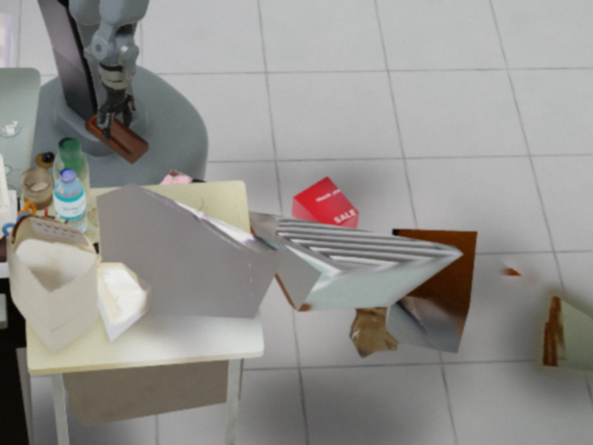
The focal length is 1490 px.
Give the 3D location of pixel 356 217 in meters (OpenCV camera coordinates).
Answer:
(0.181, -0.015, 4.489)

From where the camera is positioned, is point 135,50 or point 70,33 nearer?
point 135,50

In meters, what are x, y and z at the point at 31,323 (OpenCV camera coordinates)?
(-0.605, 0.230, 3.403)

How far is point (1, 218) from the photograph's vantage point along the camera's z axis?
3424 millimetres

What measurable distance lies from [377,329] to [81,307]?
4.082 ft

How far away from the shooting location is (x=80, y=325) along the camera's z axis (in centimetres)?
338.8

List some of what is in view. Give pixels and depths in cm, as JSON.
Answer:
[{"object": "brown rectangular container", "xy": [134, 149], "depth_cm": 361.4}]

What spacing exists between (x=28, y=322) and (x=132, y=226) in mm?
325

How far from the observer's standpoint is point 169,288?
3.47 metres

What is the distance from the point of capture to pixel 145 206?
11.245ft

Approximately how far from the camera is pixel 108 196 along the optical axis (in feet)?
11.21

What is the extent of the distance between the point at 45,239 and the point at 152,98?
132.2cm

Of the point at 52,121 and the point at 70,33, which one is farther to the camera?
the point at 52,121

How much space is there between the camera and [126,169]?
4375 millimetres

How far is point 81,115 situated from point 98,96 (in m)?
0.18

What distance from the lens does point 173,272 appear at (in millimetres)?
3459

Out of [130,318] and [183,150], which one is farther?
[183,150]

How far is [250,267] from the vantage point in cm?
349.1
